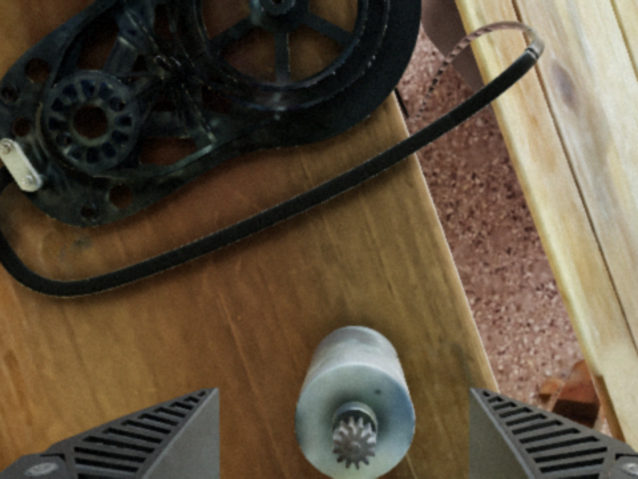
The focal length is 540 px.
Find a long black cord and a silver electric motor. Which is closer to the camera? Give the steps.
Long black cord: pixel (339, 184), depth: about 21.2 cm
Silver electric motor: pixel (359, 442), depth: about 14.0 cm
Depths: 14.0 < 21.2
Closer: silver electric motor
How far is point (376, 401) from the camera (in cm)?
15.7
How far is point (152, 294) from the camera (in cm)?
21.9
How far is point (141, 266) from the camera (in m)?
0.213
